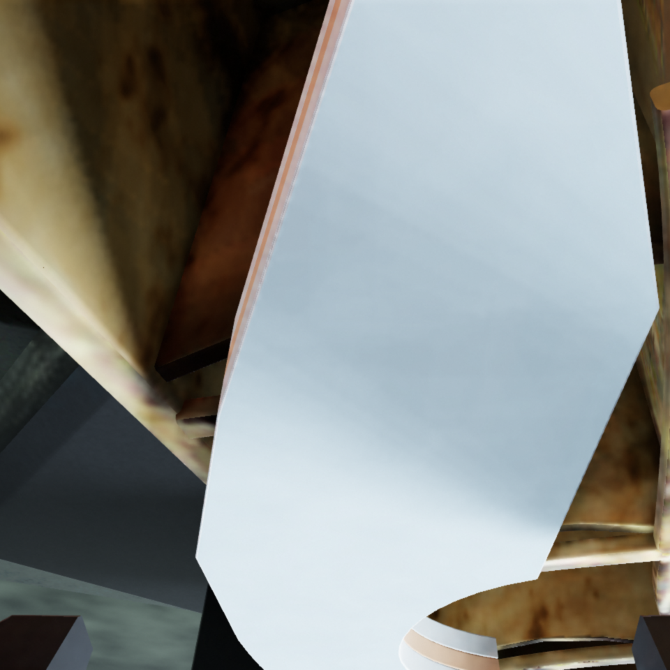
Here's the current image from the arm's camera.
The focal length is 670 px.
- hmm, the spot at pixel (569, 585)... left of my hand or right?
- right
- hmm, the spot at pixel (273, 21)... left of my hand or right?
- left
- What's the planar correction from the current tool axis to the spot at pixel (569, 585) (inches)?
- right 2in / down 3in
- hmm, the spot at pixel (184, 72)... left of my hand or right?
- left
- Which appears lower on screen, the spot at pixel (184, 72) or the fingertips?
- the fingertips
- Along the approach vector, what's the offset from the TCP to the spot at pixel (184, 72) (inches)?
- 2in
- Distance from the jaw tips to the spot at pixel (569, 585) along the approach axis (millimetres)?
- 65mm
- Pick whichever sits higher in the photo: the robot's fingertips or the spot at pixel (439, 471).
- the spot at pixel (439, 471)
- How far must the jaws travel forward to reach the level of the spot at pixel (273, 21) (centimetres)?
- 10cm
